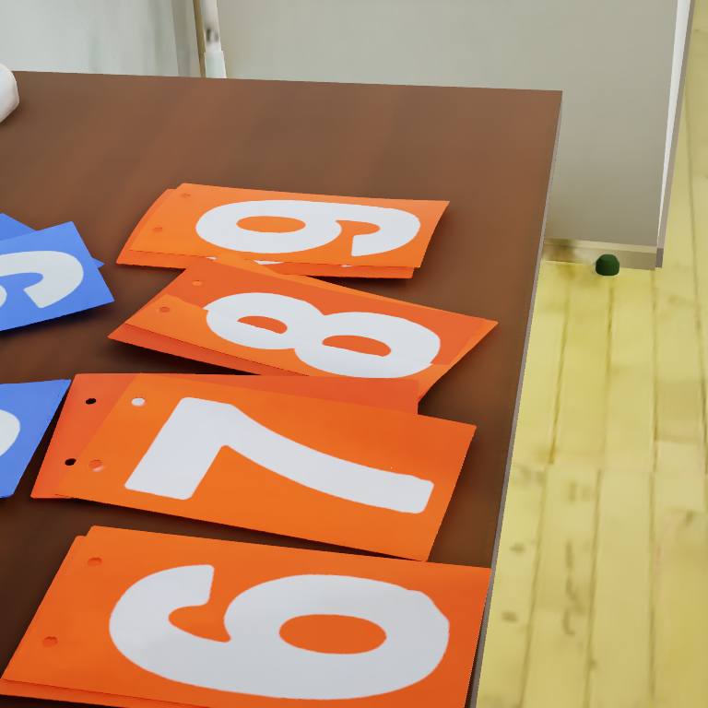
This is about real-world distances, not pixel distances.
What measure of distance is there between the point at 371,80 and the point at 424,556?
1.816 meters

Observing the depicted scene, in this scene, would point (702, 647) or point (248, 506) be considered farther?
point (702, 647)

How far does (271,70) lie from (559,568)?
38.11 inches

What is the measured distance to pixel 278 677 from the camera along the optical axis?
46.1cm

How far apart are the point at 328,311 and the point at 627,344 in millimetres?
1498

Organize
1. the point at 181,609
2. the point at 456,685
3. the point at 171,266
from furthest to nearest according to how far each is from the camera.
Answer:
the point at 171,266 > the point at 181,609 > the point at 456,685

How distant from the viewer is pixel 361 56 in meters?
2.252

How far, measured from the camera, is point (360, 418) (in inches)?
22.78

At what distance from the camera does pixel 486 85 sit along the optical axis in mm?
2228

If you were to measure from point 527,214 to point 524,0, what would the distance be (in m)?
1.474

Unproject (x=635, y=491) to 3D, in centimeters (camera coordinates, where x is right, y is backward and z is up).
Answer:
(33.5, -181.2, -16.4)

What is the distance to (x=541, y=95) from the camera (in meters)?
0.891

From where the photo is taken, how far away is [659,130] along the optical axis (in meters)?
2.198

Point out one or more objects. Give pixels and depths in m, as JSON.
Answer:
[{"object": "orange cards", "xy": [72, 419], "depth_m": 0.587}, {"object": "orange card", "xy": [204, 326], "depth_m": 0.649}]

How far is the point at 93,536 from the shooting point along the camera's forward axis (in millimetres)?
524

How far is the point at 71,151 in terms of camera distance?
2.736ft

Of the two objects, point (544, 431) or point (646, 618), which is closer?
point (646, 618)

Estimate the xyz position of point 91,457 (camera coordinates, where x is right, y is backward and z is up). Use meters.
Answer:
(-0.097, -0.565, -0.038)
